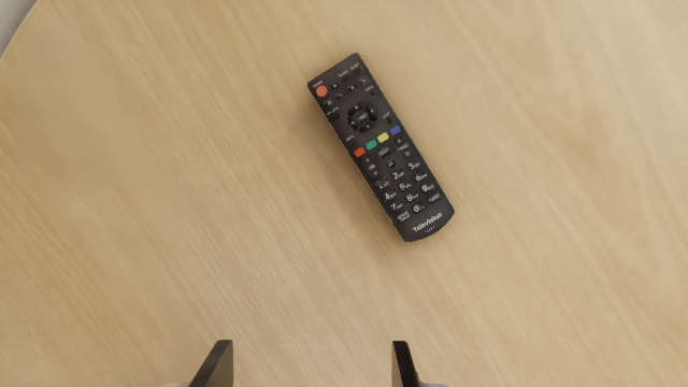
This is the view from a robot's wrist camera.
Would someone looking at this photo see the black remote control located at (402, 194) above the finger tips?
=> Yes.
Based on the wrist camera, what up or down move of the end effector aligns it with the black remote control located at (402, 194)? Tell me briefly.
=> 0.051 meters up.
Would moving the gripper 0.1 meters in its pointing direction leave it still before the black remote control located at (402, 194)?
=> yes
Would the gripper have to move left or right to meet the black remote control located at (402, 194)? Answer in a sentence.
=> Pretty sure it's right.
